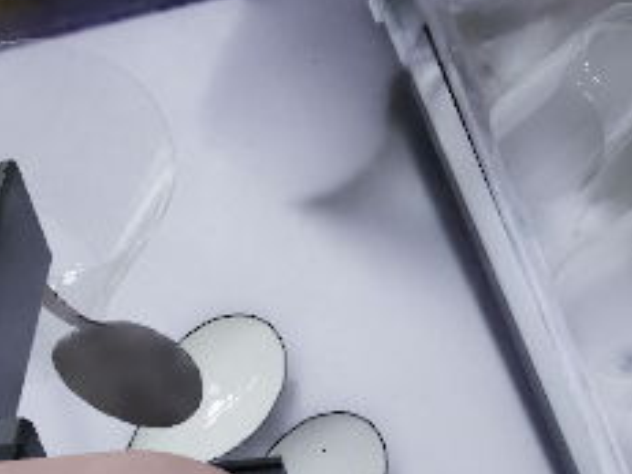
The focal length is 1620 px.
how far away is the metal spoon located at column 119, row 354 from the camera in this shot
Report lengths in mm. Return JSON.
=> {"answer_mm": 422}
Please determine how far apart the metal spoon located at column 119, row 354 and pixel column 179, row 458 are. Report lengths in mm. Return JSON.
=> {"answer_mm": 196}
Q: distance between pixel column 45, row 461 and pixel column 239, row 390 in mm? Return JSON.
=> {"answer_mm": 367}
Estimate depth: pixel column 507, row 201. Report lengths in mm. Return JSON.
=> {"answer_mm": 626}
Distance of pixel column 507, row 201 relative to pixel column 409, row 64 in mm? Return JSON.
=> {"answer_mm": 67}
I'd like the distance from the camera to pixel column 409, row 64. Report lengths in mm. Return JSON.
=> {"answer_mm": 642}
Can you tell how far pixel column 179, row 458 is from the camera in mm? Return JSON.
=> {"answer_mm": 229}
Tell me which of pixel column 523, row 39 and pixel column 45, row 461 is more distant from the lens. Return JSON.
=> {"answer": "pixel column 523, row 39"}
